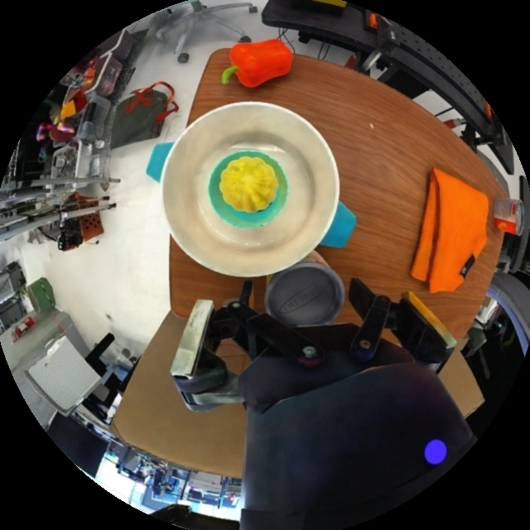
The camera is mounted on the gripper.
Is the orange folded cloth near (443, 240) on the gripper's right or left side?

Right.

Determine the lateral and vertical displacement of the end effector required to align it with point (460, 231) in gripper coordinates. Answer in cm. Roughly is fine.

23 cm right and 6 cm up.

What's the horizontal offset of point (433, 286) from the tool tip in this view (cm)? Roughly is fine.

19 cm right.

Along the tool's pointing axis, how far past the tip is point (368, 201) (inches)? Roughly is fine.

~1 in.

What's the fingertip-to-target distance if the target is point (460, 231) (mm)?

~235 mm.

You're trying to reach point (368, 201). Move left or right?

Right.

